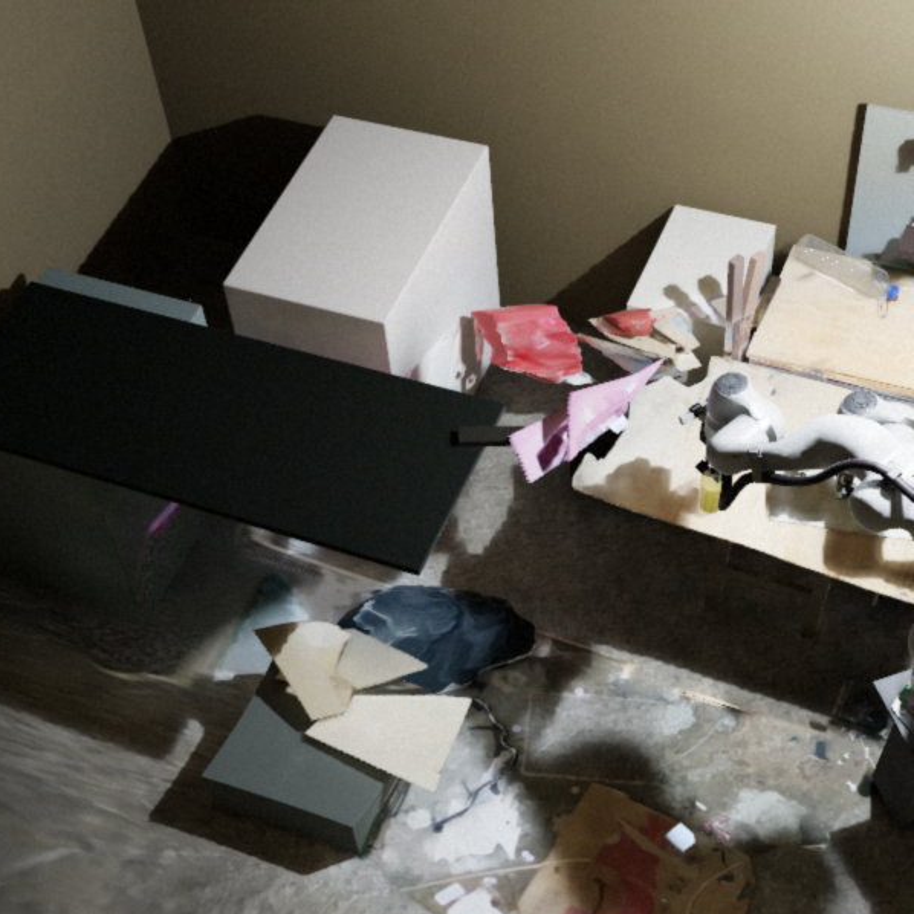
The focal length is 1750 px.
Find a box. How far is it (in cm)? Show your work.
Location: (303, 751)
Edge pixels: (301, 834), (372, 637)
Size in pixels = sqrt((372 - 301)**2 + (834 - 637)**2) = 209 px
Physical size ~ 51.8 cm
Distance = focal length * physical size / size in pixels = 1750 * 51.8 / 209 = 433.7 cm
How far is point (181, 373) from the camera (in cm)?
433.0
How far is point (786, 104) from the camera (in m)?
4.19
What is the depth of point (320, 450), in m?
4.13
